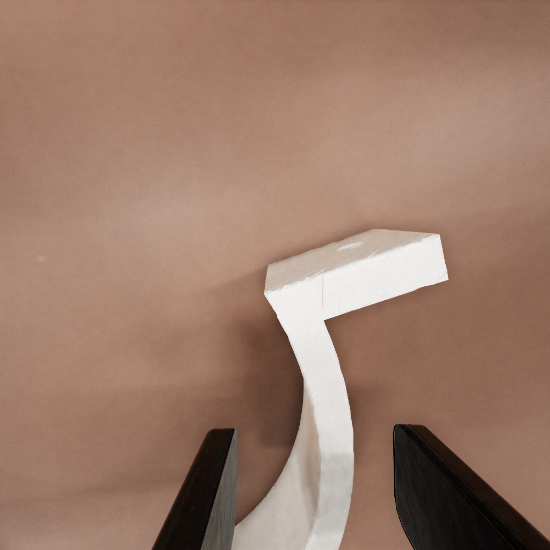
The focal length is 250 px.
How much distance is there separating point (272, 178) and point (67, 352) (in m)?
0.074

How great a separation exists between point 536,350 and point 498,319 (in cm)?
1.6

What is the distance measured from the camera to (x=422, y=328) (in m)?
0.070

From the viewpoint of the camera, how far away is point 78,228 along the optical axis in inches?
2.53

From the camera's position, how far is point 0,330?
7.0 centimetres

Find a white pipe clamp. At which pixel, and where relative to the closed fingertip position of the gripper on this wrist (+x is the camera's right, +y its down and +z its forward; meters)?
(282, 519), offset (-0.007, 0.019, 0.007)

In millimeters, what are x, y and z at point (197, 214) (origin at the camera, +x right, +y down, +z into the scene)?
(-19, -15, 64)

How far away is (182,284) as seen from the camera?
0.221 ft

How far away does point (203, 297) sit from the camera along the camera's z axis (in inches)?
2.68

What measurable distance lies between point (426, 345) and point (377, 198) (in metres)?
0.043

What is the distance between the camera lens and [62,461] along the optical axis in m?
0.079

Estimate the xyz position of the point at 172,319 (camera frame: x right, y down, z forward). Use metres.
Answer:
(-0.028, 0.012, 0.069)

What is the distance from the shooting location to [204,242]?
65 mm

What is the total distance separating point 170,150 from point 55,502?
11.6 cm

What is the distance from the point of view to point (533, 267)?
0.217 feet
